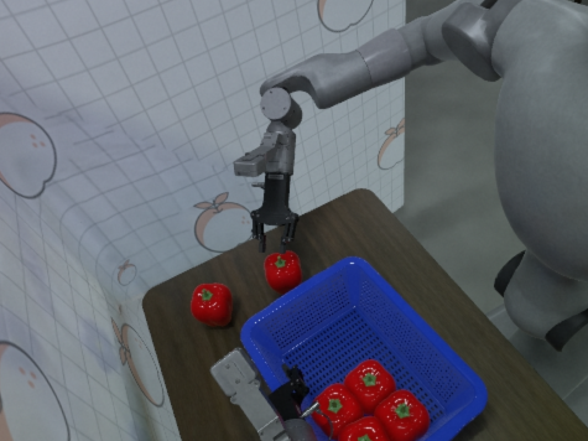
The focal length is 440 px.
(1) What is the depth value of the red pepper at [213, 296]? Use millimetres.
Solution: I'd say 864 mm.
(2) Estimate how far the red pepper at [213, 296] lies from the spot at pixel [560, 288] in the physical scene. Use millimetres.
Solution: About 599 mm, straight-line.
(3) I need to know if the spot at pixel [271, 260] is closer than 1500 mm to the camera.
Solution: Yes
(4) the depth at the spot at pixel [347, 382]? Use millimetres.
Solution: The depth is 692 mm.
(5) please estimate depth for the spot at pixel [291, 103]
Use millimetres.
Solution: It's 809 mm away.
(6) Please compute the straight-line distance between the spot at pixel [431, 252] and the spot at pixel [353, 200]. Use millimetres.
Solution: That's roughly 874 mm.
